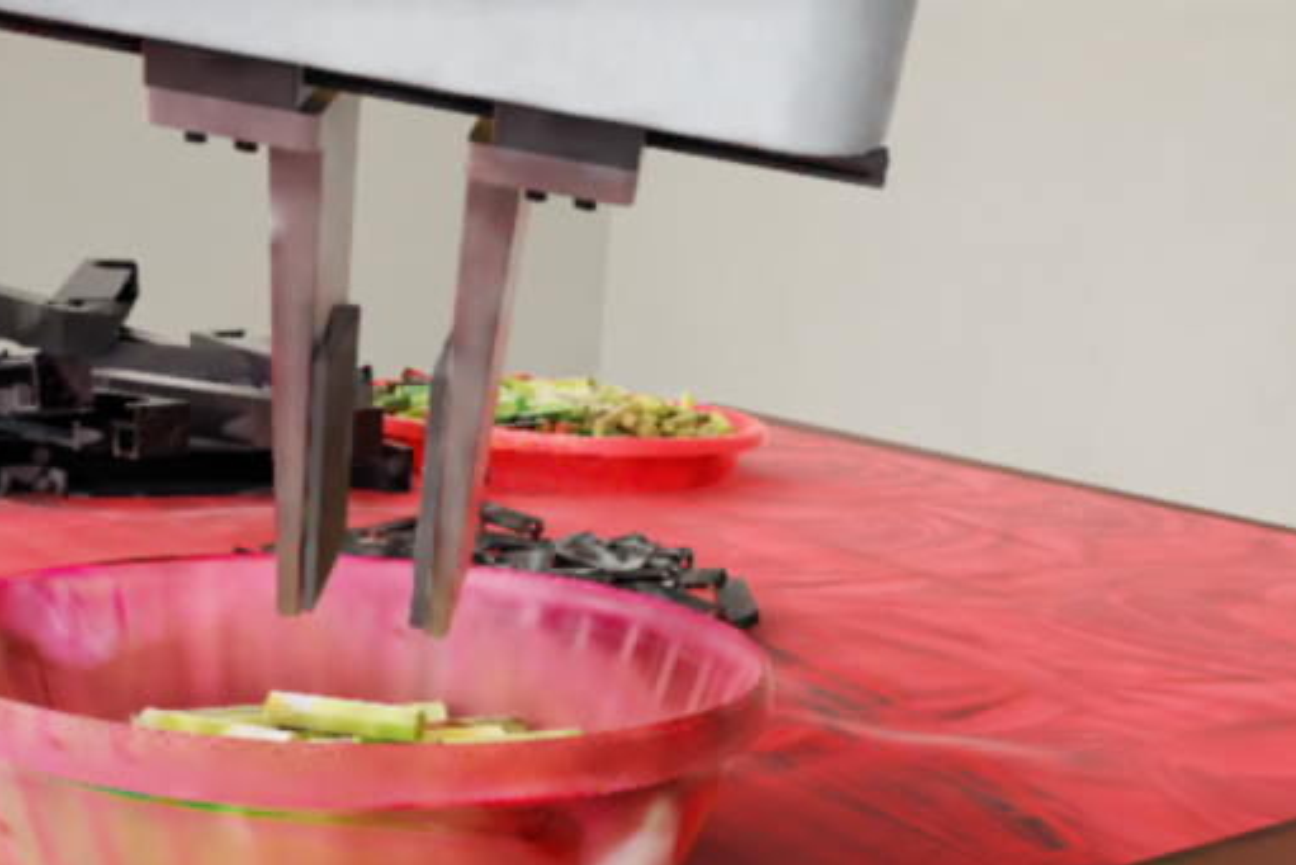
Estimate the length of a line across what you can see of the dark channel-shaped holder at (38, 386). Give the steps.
Real span ≈ 2.5 cm
Edge pixels: (35, 355), (42, 415)
Span in the image = √((42 − 35)² + (415 − 355)²) = 60 px
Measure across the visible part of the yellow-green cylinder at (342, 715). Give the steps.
Real span ≈ 3.8 cm
Edge pixels: (264, 706), (425, 726)
Span in the image = √((425 − 264)² + (726 − 706)²) = 162 px
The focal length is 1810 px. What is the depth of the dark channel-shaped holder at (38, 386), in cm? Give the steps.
Distance = focal length × real span / span in the image = 1810 × 2.5 / 60 = 75.4 cm
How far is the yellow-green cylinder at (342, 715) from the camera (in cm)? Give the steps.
Distance = focal length × real span / span in the image = 1810 × 3.8 / 162 = 42.5 cm
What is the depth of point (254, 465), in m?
0.853
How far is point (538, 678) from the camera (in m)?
0.456
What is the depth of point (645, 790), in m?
0.335
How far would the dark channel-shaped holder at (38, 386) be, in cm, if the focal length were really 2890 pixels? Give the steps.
Distance = focal length × real span / span in the image = 2890 × 2.5 / 60 = 120.4 cm
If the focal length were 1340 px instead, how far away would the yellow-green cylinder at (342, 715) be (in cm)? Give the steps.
Distance = focal length × real span / span in the image = 1340 × 3.8 / 162 = 31.4 cm
